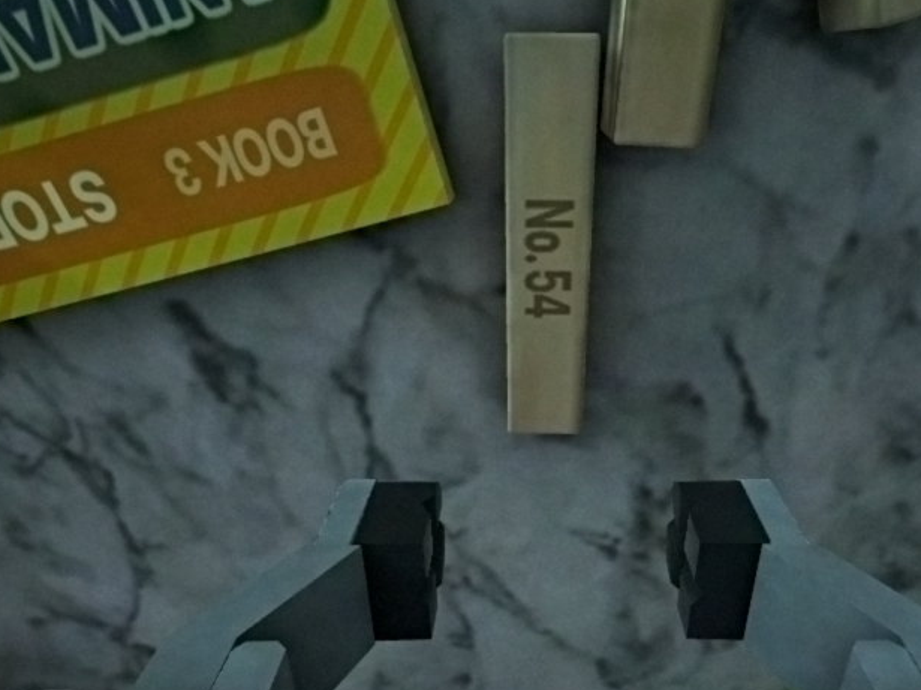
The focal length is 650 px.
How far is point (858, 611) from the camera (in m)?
0.074
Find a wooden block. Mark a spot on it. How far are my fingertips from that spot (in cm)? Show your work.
Where the fingertips would meet: pixel (555, 509), depth ≈ 10.7 cm
Wooden block: pixel (535, 295), depth ≈ 12.1 cm
Ahead = object depth - fingertip depth = 12.1 - 10.7 = 1.4 cm
Right of the fingertips ≈ -0.3 cm
Down from the fingertips ≈ -3.7 cm
Distance = sqrt(ahead^2 + right^2 + down^2) = sqrt(1.4^2 + (-0.3)^2 + (-3.7)^2) = 4.0 cm
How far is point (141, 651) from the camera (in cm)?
19.7
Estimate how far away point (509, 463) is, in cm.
16.8
